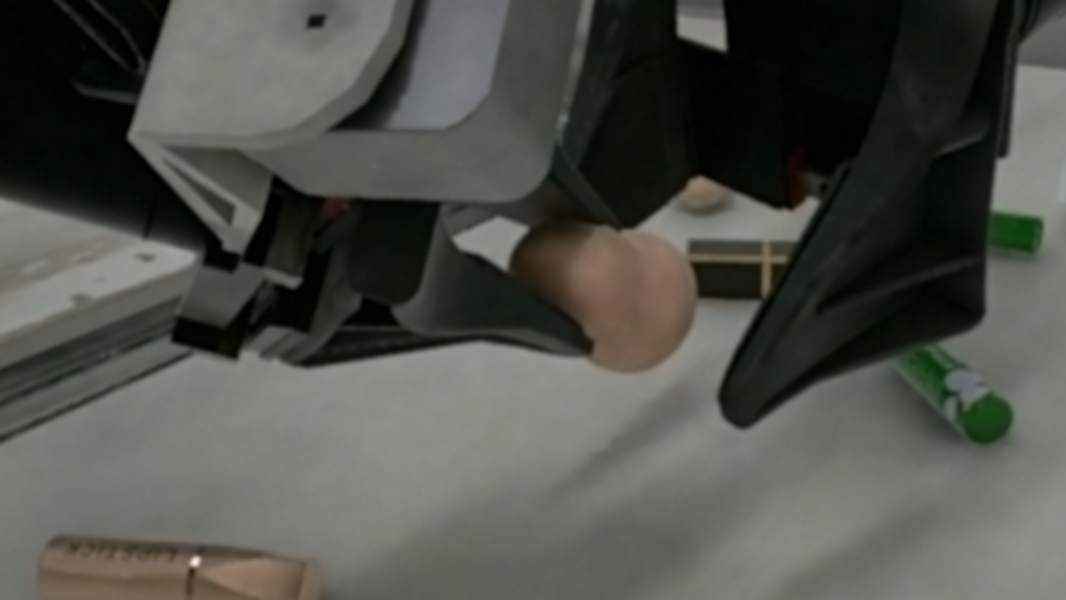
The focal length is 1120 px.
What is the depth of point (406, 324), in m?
0.206
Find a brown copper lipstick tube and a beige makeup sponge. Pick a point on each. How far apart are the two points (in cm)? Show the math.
Brown copper lipstick tube: pixel (237, 594), depth ≈ 31.7 cm
Beige makeup sponge: pixel (618, 300), depth ≈ 28.5 cm
Offset across the image ≈ 13.7 cm
Depth offset = 31.7 − 28.5 = 3.2 cm
Distance = √(offset across the image² + depth offset²) = √(13.7² + 3.2²) = 14.1 cm
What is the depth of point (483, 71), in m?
0.129
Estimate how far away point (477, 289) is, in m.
0.237
